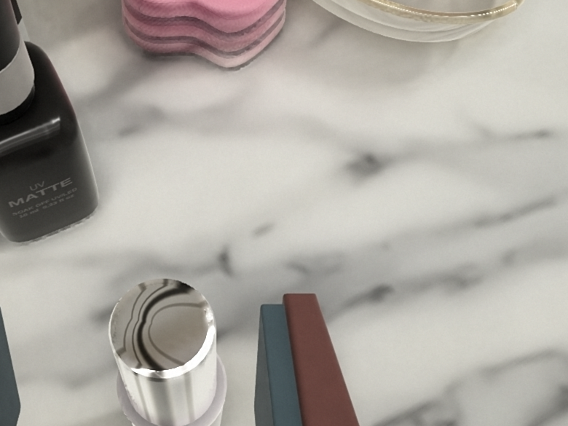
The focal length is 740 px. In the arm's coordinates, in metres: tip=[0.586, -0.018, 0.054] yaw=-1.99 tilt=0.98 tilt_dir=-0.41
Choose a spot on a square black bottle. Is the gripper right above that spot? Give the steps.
Square black bottle: at (48, 180)
Spot straight below the gripper: (150, 406)
Offset right in the image ≈ -0.027 m
Offset up in the image ≈ 0.058 m
Image right, in the arm's axes = (cos(yaw), sin(yaw)) = (cos(-1.99), sin(-1.99)) = (-0.407, -0.913)
Image up, in the arm's axes = (-sin(yaw), cos(yaw)) = (0.913, -0.407)
Move = offset right × image right + offset up × image up = -0.027 × (-0.407, -0.913) + 0.058 × (0.913, -0.407) = (0.064, 0.001) m
Target = tip + move = (0.586, -0.018) + (0.064, 0.001) = (0.650, -0.017) m
Distance to move = √(0.064² + 0.001²) = 0.064 m
Lined up (within 0.02 m)? 0.064 ≥ 0.02, so no
